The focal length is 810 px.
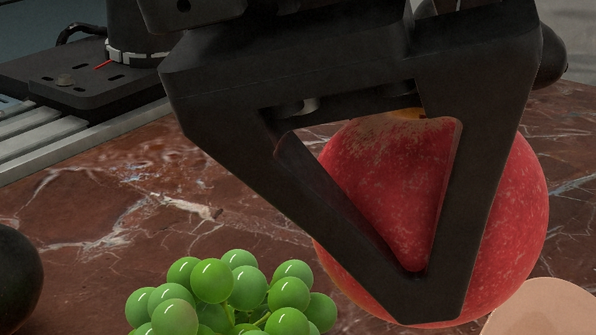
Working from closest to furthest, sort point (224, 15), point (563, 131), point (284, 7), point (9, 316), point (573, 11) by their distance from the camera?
point (224, 15)
point (284, 7)
point (9, 316)
point (563, 131)
point (573, 11)

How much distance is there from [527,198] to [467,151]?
0.137 ft

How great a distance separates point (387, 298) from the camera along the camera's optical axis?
0.602 feet

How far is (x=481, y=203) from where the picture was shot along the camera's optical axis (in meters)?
0.16

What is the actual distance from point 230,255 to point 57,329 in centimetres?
10.0

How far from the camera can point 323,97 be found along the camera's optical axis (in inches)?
6.01

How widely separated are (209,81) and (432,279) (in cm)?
6.9

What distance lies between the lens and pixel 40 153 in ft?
1.82

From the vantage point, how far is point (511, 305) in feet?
1.03

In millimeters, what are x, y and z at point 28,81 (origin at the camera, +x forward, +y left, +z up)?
(617, 206, 66)

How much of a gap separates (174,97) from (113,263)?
0.32 meters

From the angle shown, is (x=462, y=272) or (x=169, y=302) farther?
(x=169, y=302)

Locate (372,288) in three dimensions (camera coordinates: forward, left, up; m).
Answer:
(0.182, -0.017, -0.027)

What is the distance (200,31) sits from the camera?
164mm

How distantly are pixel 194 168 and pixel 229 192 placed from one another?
0.04 meters

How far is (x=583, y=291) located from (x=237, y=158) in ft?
0.70

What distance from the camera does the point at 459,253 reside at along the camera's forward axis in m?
0.17

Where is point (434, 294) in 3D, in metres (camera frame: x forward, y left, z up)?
(0.181, -0.031, -0.028)

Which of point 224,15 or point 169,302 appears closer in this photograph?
point 224,15

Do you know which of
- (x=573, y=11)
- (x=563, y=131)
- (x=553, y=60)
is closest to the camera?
(x=553, y=60)

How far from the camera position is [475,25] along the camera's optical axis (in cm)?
14.0

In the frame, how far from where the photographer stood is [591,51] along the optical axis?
31.05 inches

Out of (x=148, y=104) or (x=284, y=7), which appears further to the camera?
(x=148, y=104)
